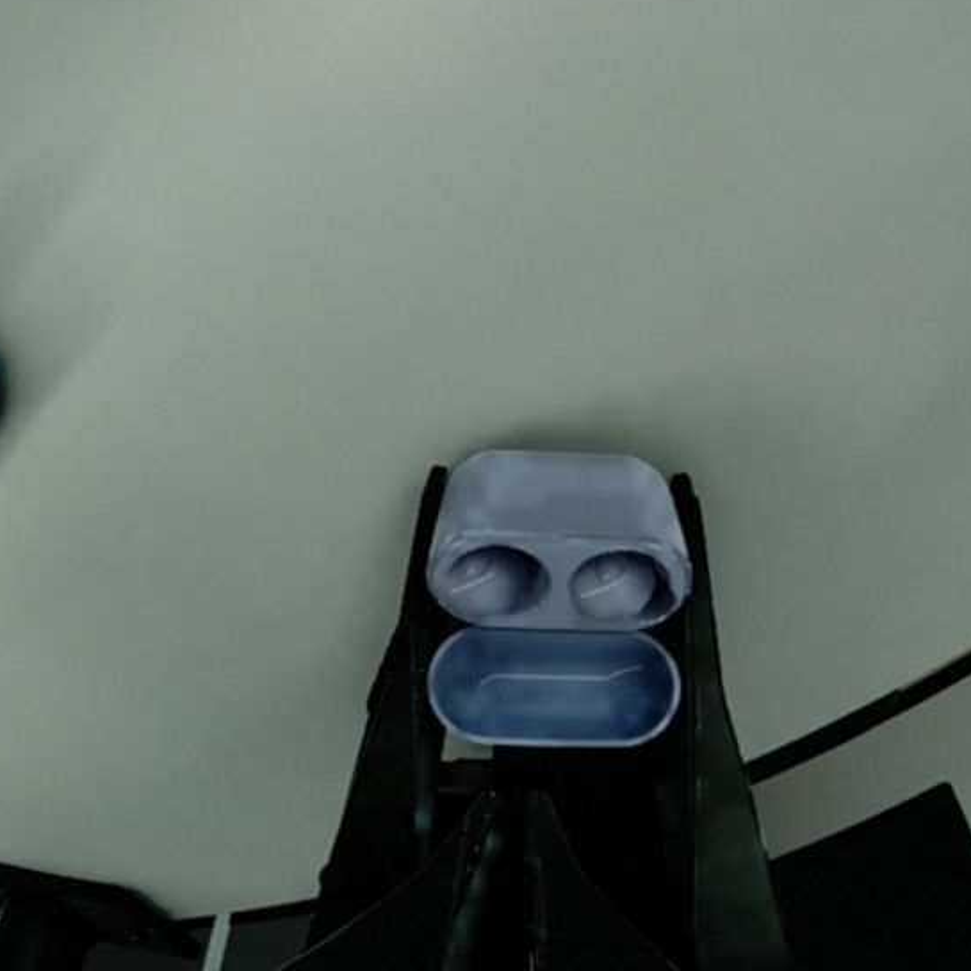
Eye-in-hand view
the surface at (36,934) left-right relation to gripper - Left
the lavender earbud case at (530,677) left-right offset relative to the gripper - Right 3 millimeters
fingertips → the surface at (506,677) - 24 millimeters
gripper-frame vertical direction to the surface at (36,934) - Down
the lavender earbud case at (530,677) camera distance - 129 millimeters
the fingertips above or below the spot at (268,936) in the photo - Above
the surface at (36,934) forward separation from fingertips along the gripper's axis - 6 millimeters
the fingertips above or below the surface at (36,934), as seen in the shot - Above
